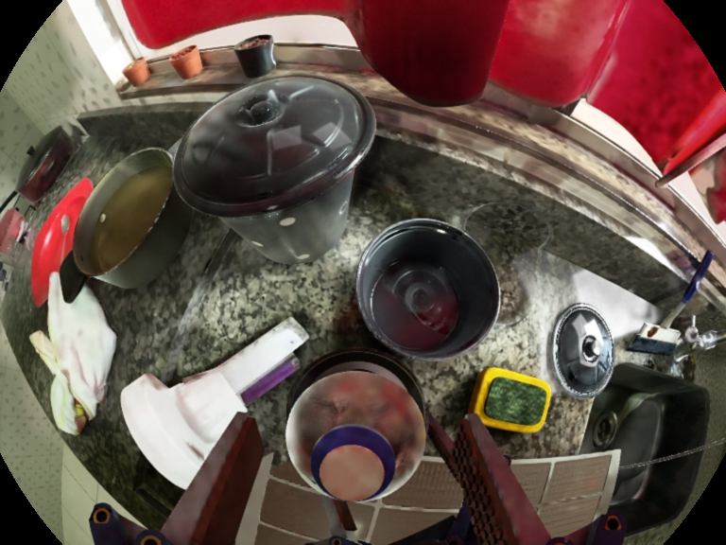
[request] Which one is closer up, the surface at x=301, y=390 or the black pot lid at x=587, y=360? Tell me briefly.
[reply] The surface at x=301, y=390 is closest.
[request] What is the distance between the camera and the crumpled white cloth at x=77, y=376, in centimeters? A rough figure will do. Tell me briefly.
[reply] Around 21 centimeters.
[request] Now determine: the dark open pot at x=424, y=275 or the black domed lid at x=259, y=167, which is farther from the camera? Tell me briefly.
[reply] The dark open pot is the farther one.
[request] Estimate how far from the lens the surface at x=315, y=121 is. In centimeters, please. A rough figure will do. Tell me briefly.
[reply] Roughly 19 centimeters.
